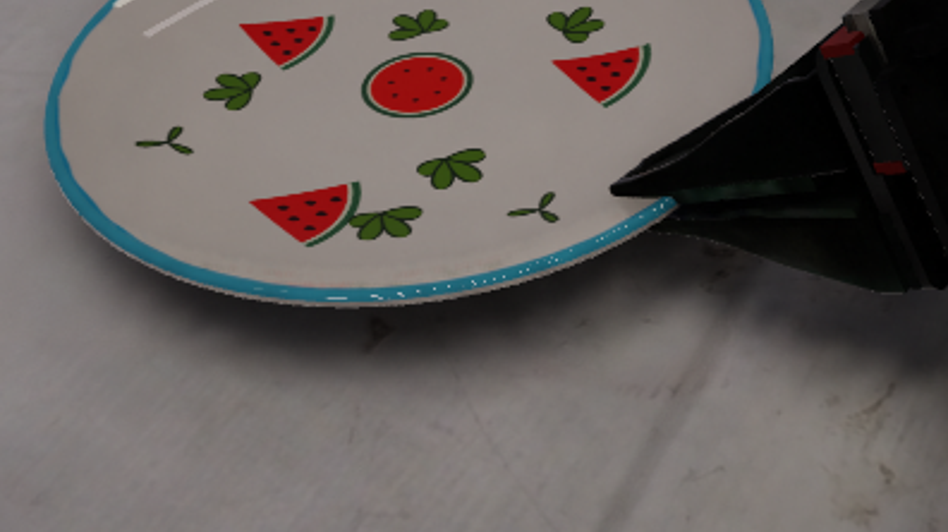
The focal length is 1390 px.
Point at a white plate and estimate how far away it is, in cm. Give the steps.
Position in the image: (441, 58)
Edges: (45, 143), (772, 39)
Size in pixels = √((772 - 45)² + (143 - 39)²) = 734 px
Physical size ≈ 20.4 cm
Distance = focal length · physical size / size in pixels = 1390 · 20.4 / 734 = 38.6 cm
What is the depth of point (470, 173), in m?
0.376
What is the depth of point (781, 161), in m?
0.309
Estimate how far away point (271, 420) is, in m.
0.344
